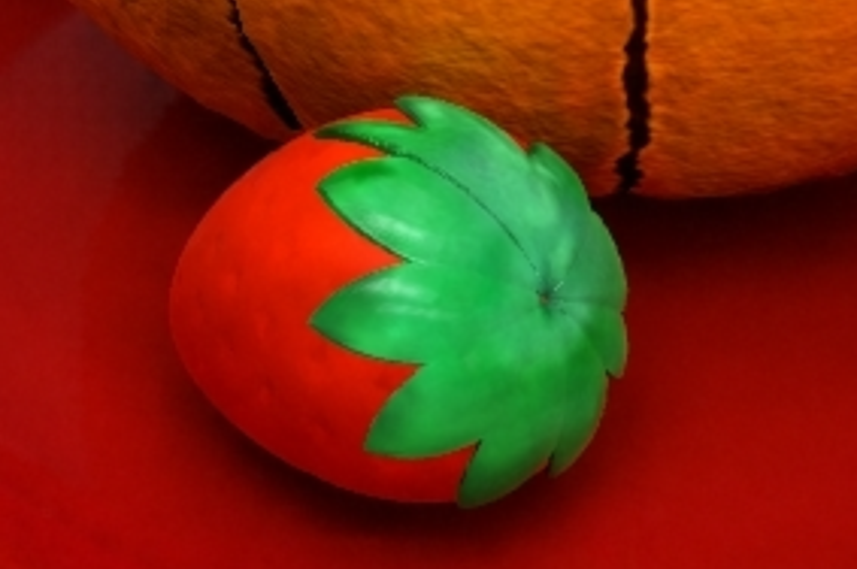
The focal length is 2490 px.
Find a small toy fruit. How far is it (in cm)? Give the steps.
Position in the image: (422, 237)
Edges: (212, 207), (604, 392)
Size in the image = sqrt((604 - 212)^2 + (392 - 207)^2) = 433 px
Real size ≈ 4.2 cm
Depth = focal length * real size / size in the image = 2490 * 4.2 / 433 = 24.2 cm
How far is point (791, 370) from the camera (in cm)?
26.4
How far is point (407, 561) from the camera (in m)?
0.248
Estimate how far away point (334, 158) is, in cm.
24.0
